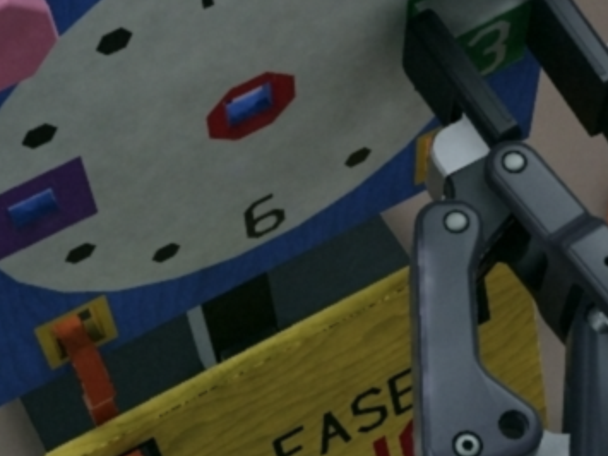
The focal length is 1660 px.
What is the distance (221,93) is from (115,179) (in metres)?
0.031

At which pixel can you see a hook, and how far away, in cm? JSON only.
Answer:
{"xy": [72, 328], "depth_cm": 42.4}

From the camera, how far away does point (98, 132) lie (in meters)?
0.349

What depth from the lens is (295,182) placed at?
0.413m

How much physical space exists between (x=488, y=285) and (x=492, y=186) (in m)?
0.158

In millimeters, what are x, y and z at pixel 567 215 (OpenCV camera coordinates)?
(53, -3, 335)

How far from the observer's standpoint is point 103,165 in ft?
1.183

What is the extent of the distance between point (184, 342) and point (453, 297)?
291mm

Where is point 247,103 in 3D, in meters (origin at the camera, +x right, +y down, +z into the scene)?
(-0.013, -0.028, 0.379)

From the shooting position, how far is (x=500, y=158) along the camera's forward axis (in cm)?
34.2

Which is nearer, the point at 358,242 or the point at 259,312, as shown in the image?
the point at 259,312

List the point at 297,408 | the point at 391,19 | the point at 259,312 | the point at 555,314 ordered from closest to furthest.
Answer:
the point at 555,314 < the point at 391,19 < the point at 297,408 < the point at 259,312

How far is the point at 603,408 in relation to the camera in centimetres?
31.9

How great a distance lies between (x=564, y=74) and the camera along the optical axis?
371 mm

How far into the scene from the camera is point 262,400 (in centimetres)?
48.1

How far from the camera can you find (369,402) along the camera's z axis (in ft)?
1.659

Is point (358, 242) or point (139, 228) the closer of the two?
point (139, 228)

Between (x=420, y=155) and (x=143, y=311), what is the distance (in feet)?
0.272
